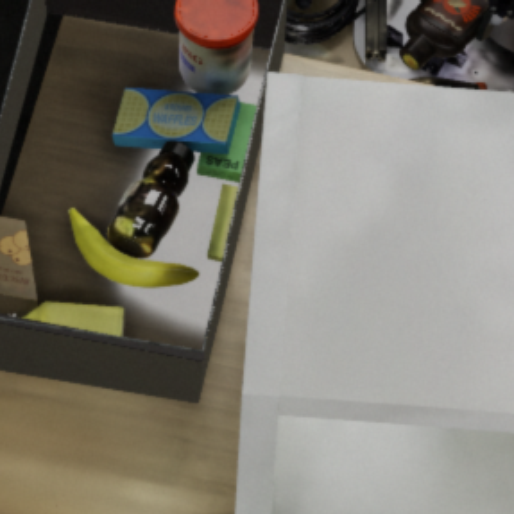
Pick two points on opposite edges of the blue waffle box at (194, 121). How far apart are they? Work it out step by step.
True size ≈ 13.6 cm
Opposite edges: (118, 116), (236, 125)
Size in pixels = √((236 − 118)² + (125 − 116)²) = 118 px
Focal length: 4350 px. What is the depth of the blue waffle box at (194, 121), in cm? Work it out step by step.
Depth = focal length × true size ÷ size in pixels = 4350 × 13.6 ÷ 118 = 501.4 cm
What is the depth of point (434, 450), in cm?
468.0
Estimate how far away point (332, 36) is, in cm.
529.4
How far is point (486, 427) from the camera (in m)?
4.301
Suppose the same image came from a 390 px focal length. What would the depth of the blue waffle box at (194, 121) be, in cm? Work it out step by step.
Depth = focal length × true size ÷ size in pixels = 390 × 13.6 ÷ 118 = 44.9 cm
